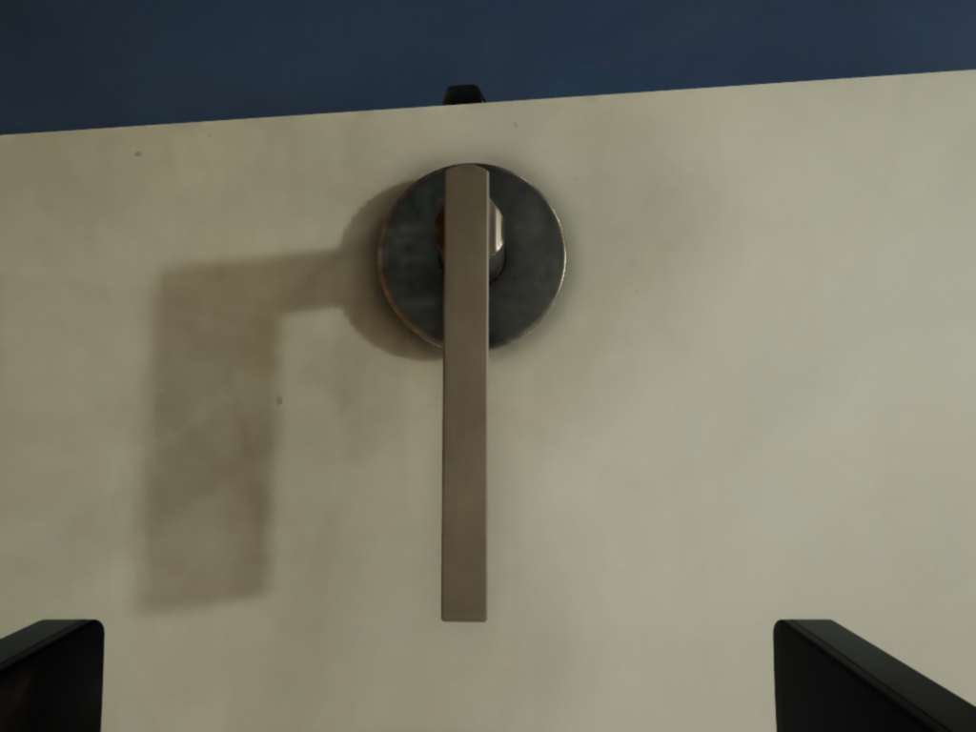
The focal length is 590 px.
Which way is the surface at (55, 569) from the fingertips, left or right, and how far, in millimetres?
149 millimetres to the left
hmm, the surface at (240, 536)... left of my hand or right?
Left
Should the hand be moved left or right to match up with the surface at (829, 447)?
Right
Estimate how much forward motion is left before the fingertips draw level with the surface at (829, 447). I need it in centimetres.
Roughly 12.6 centimetres
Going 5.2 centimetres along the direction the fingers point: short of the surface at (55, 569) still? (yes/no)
Yes
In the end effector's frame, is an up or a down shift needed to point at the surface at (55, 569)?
Down
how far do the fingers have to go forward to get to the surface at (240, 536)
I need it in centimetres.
Roughly 12.7 centimetres
